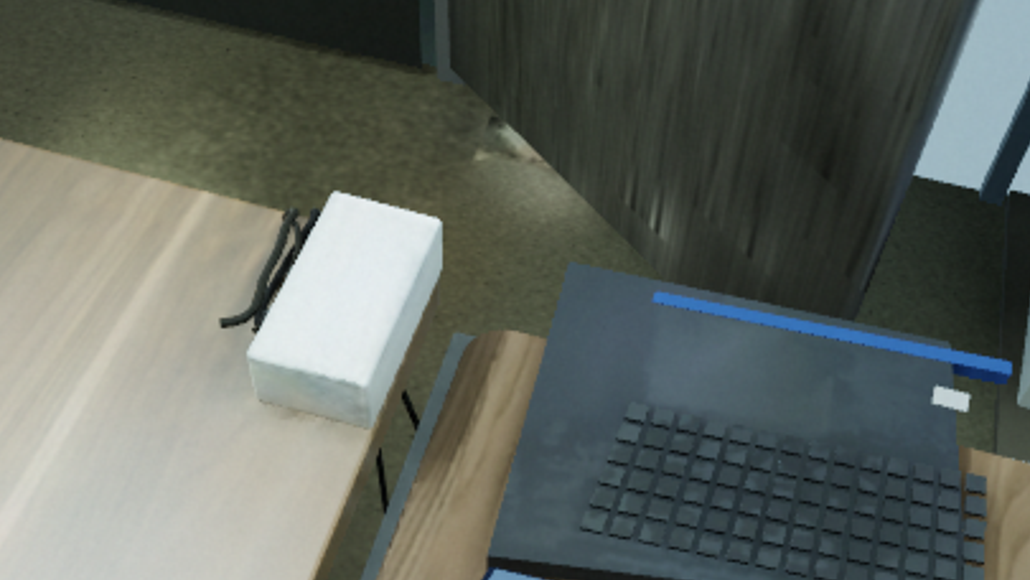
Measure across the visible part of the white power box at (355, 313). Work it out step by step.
Physical size ≈ 8.3 cm
Opposite edges: (284, 282), (411, 337)
Size in pixels = √((411 − 284)² + (337 − 282)²) = 138 px
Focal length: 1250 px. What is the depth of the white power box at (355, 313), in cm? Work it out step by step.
Depth = focal length × physical size / size in pixels = 1250 × 8.3 / 138 = 75.2 cm
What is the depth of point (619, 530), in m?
0.764
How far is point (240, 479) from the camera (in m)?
0.727
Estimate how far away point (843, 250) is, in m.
1.613
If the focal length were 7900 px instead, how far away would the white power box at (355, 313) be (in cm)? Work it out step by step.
Depth = focal length × physical size / size in pixels = 7900 × 8.3 / 138 = 475.1 cm
